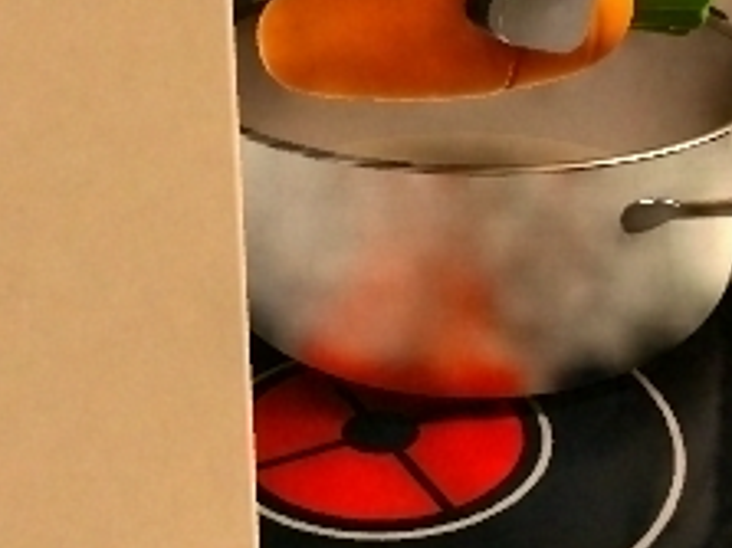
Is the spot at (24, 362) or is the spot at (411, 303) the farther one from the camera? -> the spot at (411, 303)
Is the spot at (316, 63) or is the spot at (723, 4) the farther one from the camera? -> the spot at (723, 4)
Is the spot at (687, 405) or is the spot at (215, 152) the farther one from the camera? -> the spot at (687, 405)
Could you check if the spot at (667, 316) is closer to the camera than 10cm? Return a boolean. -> false
